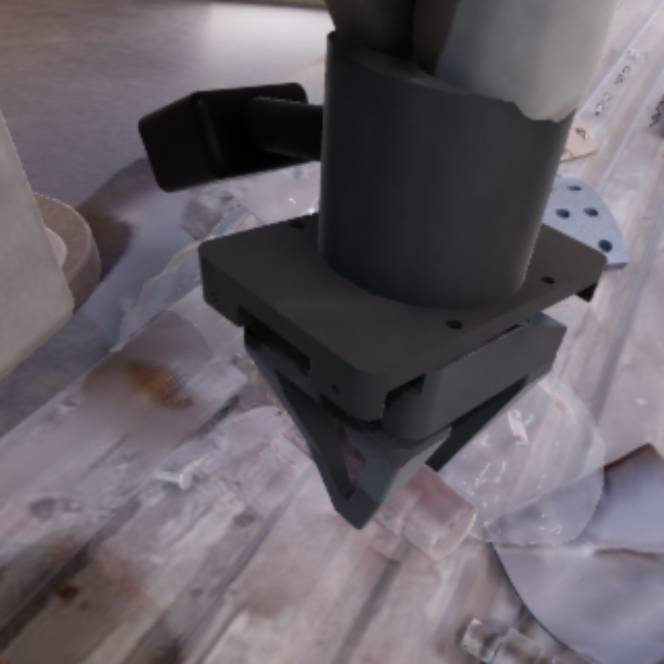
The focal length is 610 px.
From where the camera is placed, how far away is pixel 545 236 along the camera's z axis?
193 millimetres

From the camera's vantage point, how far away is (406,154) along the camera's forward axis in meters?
0.136

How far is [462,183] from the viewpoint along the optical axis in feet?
0.446

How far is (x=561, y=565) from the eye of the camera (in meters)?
0.328

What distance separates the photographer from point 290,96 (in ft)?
0.715

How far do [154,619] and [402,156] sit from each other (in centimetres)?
29.0

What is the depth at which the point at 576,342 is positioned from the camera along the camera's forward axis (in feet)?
1.691

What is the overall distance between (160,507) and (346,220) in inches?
11.21

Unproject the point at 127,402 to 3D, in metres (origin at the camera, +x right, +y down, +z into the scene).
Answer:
(-0.142, 0.056, 0.458)

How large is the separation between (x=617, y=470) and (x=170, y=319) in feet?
1.213

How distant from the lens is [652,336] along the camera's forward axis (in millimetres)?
523

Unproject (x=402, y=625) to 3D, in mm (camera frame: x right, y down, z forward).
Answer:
(38, 160, 305)

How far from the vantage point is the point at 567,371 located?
0.485 metres
